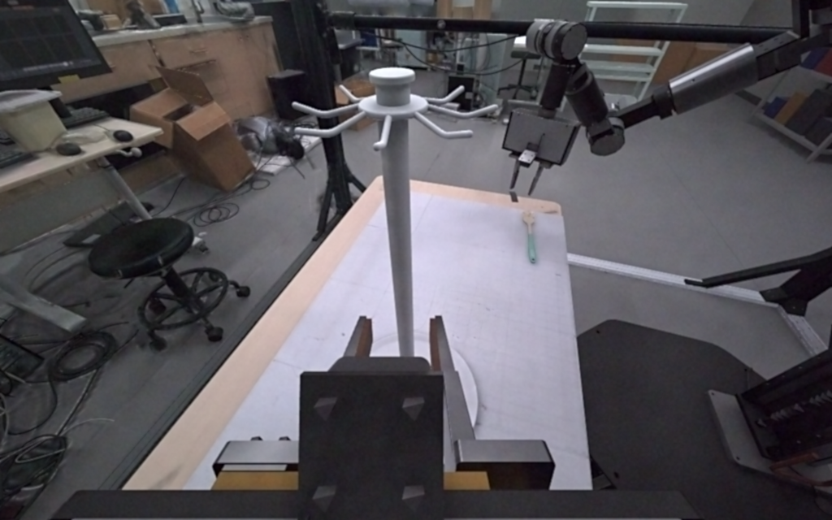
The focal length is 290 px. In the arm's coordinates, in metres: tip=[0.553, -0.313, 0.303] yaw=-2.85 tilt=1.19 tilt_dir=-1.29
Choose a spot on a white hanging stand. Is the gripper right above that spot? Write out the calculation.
White hanging stand: pixel (390, 115)
Where the gripper would land: (408, 463)
Offset right in the image ≈ -0.006 m
Offset up in the image ≈ 0.072 m
Image right, in the arm's axes = (cos(yaw), sin(yaw)) = (cos(-2.85), sin(-2.85)) = (-0.958, -0.287)
Image up, in the arm's axes = (-sin(yaw), cos(yaw)) = (0.287, -0.958)
Move = offset right × image right + offset up × image up = -0.006 × (-0.958, -0.287) + 0.072 × (0.287, -0.958) = (0.026, -0.067) m
New position = tip + move = (0.553, -0.313) + (0.026, -0.067) = (0.579, -0.380) m
Length of the move = √(0.026² + (-0.067)²) = 0.072 m
Lined up (within 0.02 m)? 0.072 ≥ 0.02, so no
